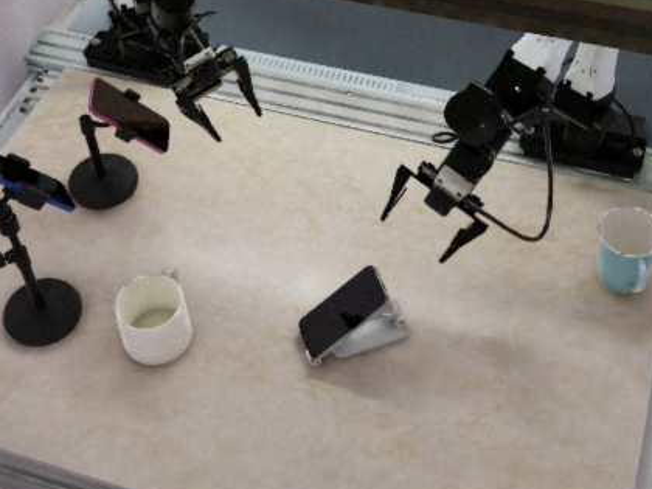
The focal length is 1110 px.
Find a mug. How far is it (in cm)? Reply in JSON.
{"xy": [143, 300], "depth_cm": 159.5}
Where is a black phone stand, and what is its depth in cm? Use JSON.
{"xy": [110, 179], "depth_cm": 178.3}
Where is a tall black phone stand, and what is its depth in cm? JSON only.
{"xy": [38, 319], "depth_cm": 159.4}
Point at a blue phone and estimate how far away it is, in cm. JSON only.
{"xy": [5, 166], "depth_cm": 142.5}
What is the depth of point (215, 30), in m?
2.07
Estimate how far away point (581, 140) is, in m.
1.76
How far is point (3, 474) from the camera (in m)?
1.49
